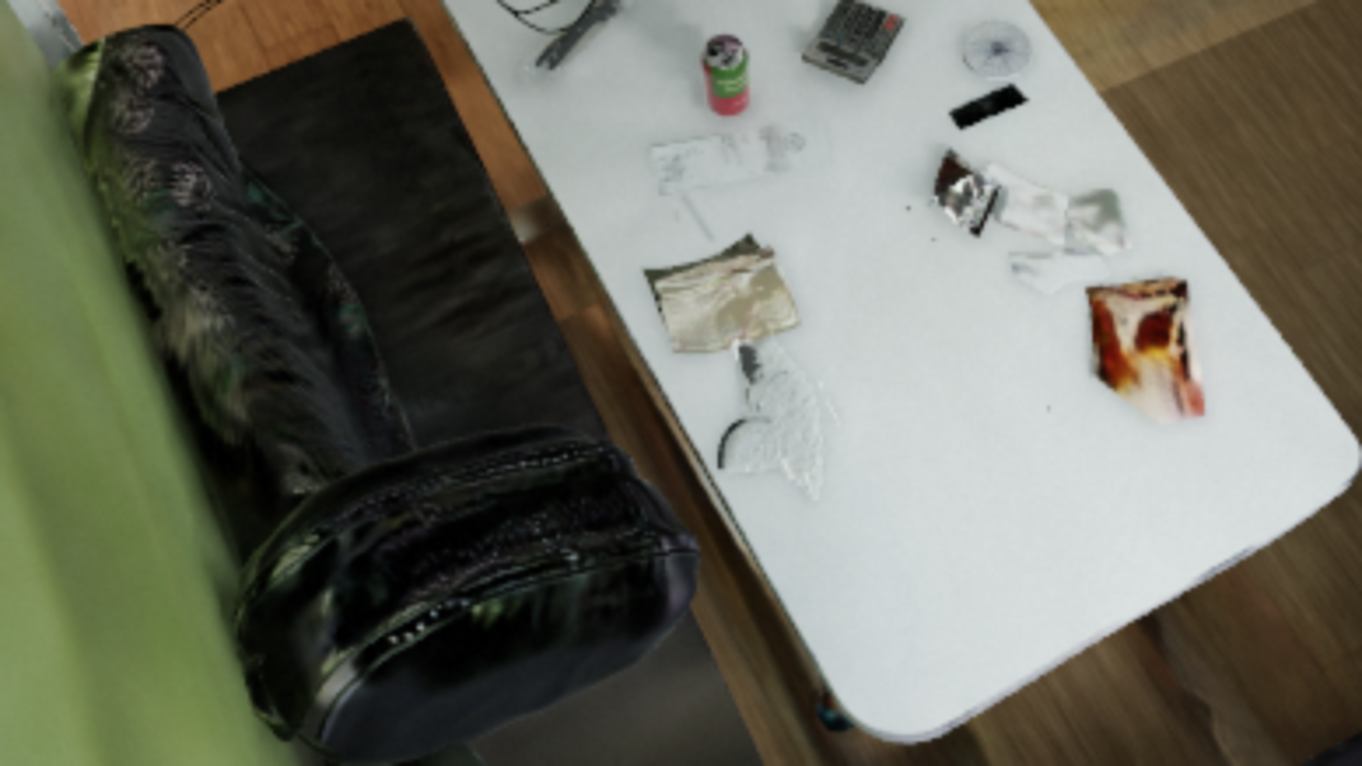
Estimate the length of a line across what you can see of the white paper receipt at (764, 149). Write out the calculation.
True size ≈ 24.4 cm
Edges: (655, 170), (825, 138)
Size in the image = √((825 - 655)² + (170 - 138)²) = 173 px
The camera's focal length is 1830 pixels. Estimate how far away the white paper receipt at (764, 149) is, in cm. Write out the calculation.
Depth = focal length · true size / size in the image = 1830 · 24.4 / 173 = 258.1 cm
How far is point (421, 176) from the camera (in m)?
2.796
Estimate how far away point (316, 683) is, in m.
2.044
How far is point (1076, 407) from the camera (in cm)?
240.9
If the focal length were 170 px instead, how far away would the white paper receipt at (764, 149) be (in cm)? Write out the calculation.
Depth = focal length · true size / size in the image = 170 · 24.4 / 173 = 24.0 cm
